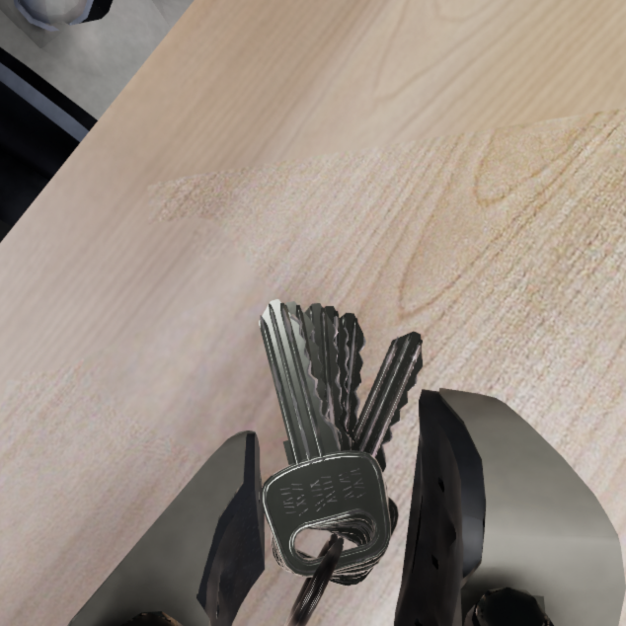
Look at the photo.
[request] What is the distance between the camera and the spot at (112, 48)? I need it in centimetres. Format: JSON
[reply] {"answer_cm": 46}
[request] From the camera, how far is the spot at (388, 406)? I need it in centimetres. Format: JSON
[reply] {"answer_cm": 14}
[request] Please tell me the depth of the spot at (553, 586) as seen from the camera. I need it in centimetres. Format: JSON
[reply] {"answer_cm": 8}
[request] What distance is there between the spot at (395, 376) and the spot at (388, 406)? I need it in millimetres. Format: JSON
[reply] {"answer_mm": 6}
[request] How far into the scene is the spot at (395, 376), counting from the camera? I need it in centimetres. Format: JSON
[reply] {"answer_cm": 14}
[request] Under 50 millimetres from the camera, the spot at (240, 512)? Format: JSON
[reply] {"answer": false}
